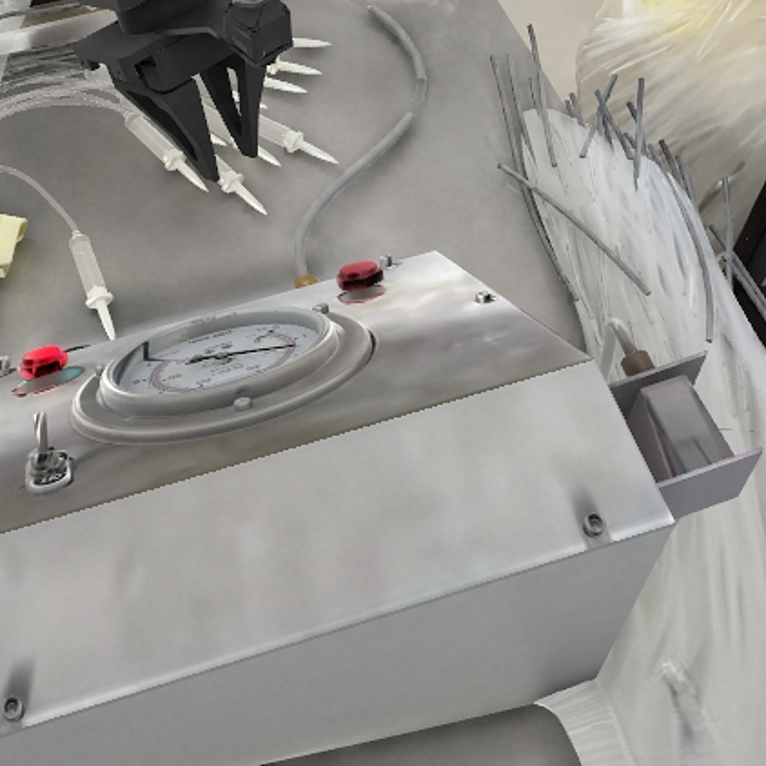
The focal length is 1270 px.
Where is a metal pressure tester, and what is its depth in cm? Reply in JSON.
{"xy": [425, 509], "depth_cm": 44.3}
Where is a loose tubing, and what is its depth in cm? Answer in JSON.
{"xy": [618, 182], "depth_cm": 76.9}
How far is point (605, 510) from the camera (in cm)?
43.9
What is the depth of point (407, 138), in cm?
81.2
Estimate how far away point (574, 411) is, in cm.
46.2
